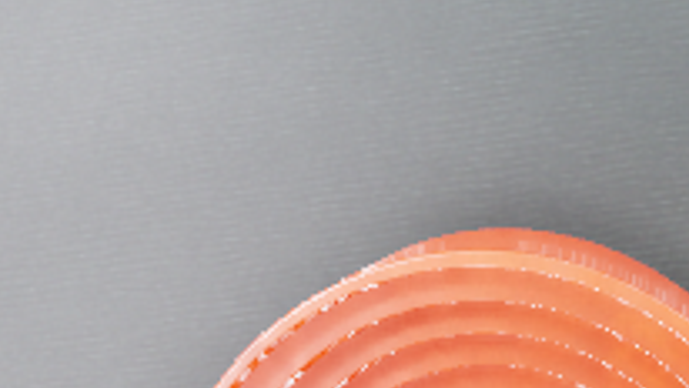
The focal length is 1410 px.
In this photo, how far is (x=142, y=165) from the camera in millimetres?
253

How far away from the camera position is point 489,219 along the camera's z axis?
240 mm

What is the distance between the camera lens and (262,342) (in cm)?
19.6

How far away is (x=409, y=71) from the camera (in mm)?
243

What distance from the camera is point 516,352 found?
205mm

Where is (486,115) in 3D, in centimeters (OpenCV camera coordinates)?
(2.4, -1.3, 24.0)

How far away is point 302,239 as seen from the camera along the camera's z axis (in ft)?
0.810

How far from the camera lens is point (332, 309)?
200mm

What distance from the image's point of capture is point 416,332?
0.202m

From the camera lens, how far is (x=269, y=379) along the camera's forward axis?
0.661 feet
